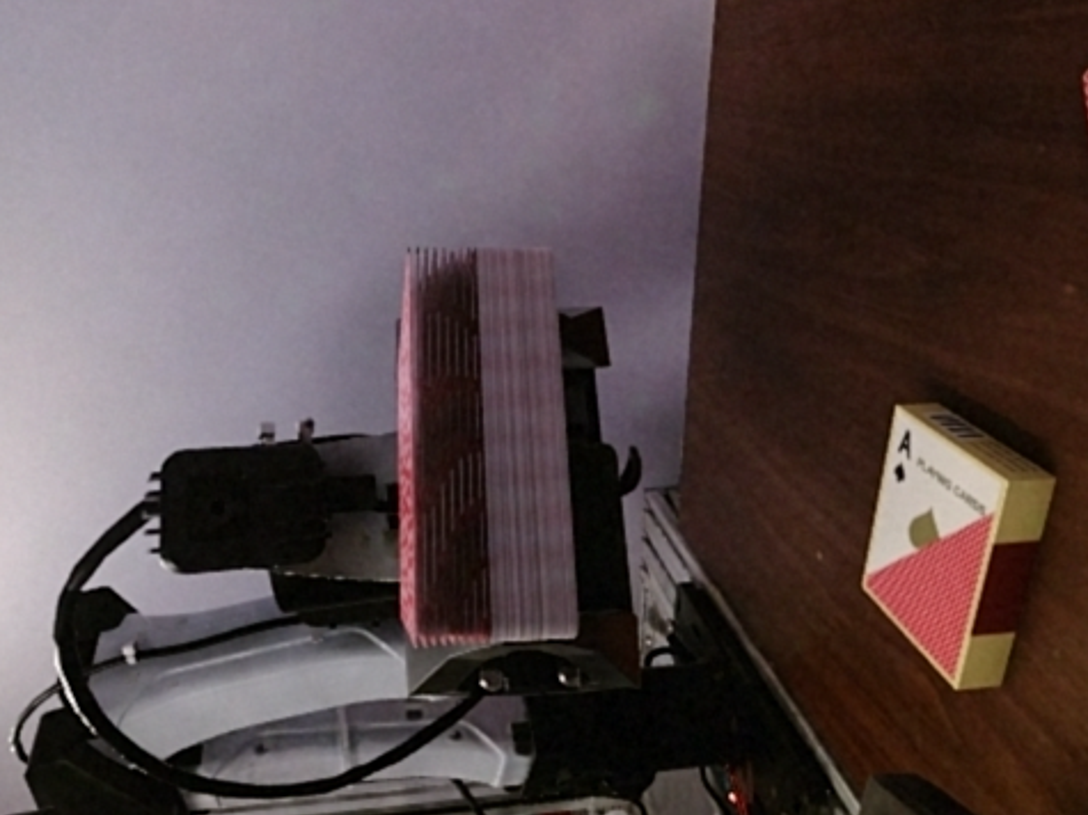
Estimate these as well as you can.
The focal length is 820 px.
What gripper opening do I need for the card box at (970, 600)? 68 mm.
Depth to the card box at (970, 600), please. 306 mm.
